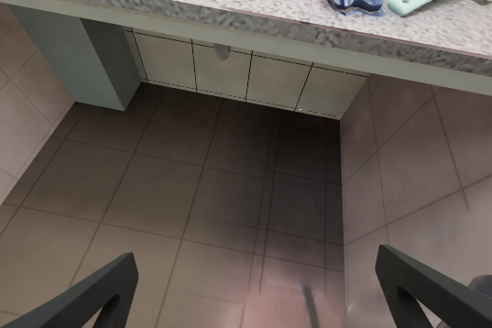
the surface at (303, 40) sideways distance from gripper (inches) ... right by 2.4
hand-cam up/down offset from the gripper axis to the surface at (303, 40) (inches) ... up by 3.5
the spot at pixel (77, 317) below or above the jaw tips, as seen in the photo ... below
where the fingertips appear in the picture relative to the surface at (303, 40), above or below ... below
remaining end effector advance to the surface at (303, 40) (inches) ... 9.3
